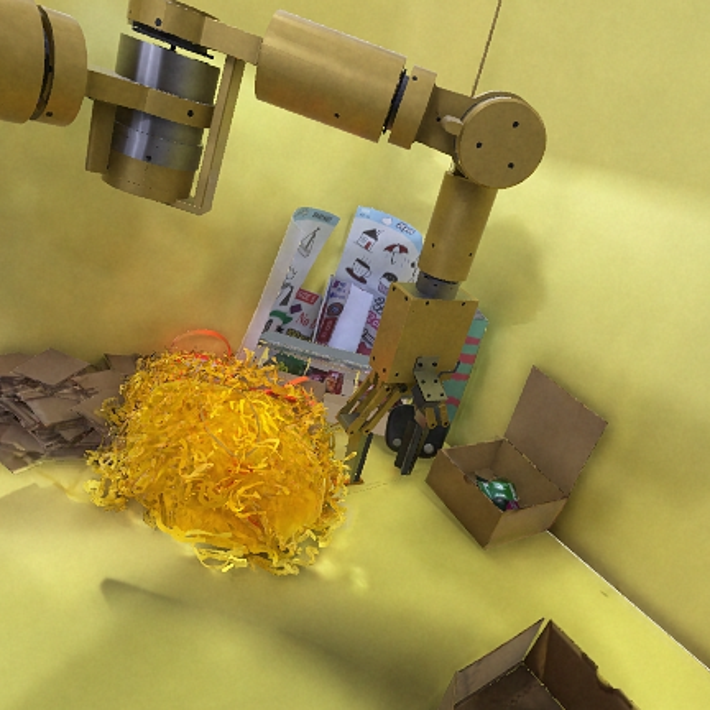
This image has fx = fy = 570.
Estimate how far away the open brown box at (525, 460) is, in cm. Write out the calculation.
Actual size ≈ 18.6 cm
Edges: (459, 520), (586, 406)
Size in the image = √((586 − 459)² + (520 − 406)²) = 171 px
Depth = focal length × actual size ÷ size in the image = 570 × 18.6 ÷ 171 = 62.0 cm
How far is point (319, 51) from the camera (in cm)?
41.8
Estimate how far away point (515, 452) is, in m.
0.705
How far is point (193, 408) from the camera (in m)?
0.574
